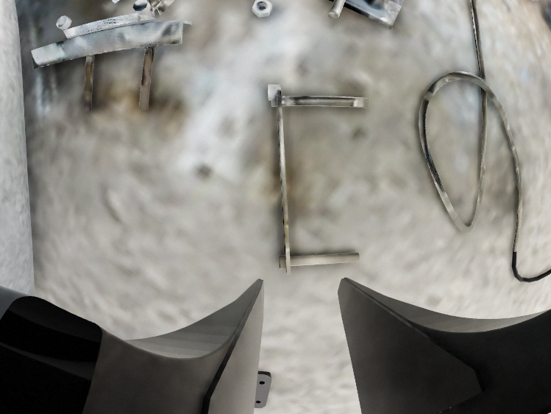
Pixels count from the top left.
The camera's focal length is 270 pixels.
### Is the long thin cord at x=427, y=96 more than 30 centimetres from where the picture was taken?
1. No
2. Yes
1

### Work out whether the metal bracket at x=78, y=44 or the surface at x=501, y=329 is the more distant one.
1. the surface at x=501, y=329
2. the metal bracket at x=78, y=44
2

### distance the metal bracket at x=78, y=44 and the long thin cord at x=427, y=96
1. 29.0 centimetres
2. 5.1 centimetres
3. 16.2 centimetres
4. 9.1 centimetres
1

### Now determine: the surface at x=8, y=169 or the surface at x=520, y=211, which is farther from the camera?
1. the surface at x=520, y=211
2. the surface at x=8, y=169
1

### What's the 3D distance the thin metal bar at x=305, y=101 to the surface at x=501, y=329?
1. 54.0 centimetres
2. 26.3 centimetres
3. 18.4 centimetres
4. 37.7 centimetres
3

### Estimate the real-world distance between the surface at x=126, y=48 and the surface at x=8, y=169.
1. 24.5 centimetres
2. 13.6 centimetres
2

